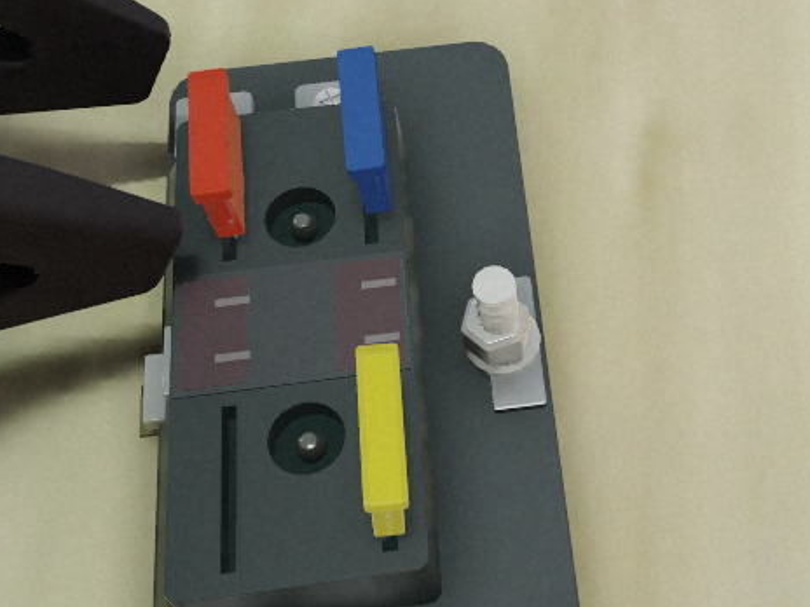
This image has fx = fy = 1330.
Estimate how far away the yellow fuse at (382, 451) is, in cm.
13.9
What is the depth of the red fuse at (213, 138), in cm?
15.9
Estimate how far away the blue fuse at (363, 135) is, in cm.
16.0
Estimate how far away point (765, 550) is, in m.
0.159
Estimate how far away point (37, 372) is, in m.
0.172
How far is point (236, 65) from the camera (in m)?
0.197
